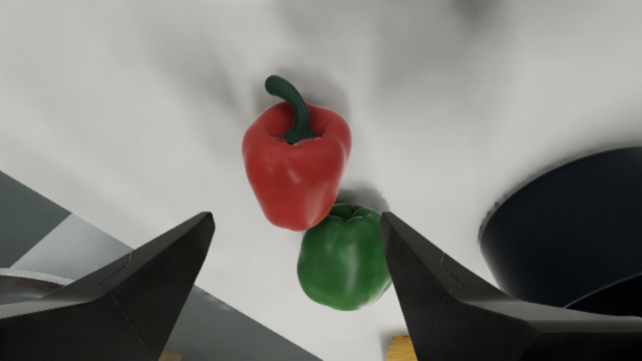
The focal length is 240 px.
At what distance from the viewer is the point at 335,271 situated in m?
0.18

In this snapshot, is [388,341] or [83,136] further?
[388,341]

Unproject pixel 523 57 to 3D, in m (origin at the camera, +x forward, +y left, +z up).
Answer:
(0.140, -0.117, 0.071)

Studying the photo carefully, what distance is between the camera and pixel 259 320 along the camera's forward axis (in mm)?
353

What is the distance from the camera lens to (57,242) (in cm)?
38.2

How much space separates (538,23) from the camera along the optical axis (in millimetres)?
129

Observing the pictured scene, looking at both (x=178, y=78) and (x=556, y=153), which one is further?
(x=556, y=153)

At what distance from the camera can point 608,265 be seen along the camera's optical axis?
132mm

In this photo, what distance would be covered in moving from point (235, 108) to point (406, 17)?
0.368ft

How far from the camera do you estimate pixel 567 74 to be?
146 millimetres

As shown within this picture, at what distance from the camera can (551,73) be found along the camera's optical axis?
0.476ft

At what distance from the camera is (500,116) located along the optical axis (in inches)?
6.37

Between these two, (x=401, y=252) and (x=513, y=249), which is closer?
(x=401, y=252)

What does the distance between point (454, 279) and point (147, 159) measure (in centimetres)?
20.6

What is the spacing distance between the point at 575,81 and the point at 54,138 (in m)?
0.34

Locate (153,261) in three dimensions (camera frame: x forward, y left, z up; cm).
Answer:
(7.8, 5.4, -2.6)

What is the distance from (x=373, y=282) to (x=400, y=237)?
110mm
